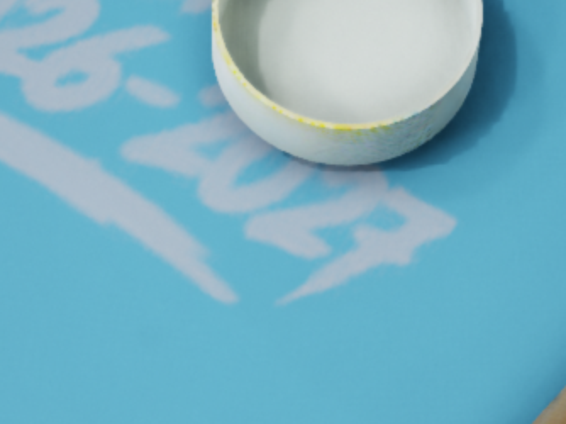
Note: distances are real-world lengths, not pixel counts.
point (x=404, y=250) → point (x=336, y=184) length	2.1 centimeters
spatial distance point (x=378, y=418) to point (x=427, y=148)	6.1 centimeters
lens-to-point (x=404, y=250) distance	29.6 centimeters
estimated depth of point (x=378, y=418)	28.3 centimeters
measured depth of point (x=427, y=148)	30.5 centimeters
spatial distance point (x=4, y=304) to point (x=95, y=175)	3.4 centimeters
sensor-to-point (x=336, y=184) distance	30.2 centimeters
